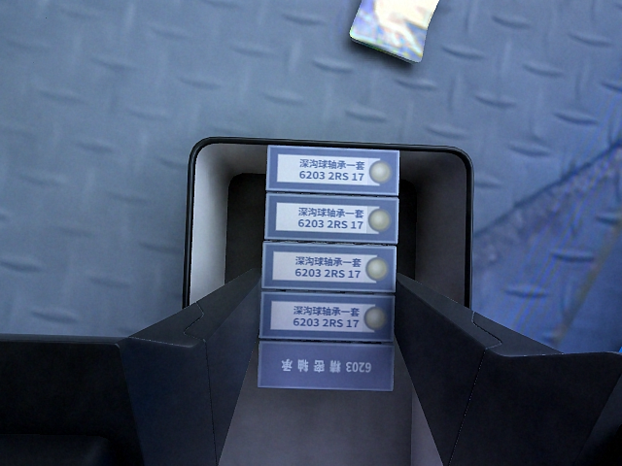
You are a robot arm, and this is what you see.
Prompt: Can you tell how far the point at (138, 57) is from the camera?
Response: 14.7 cm.

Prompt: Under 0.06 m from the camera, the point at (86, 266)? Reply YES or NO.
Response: NO

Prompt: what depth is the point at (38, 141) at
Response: It's roughly 14.5 cm from the lens.

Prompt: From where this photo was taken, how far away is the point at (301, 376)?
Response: I'd say 9.8 cm.

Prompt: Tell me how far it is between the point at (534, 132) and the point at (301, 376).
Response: 16.3 cm or so.

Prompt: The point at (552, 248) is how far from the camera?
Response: Depth: 15.1 cm.

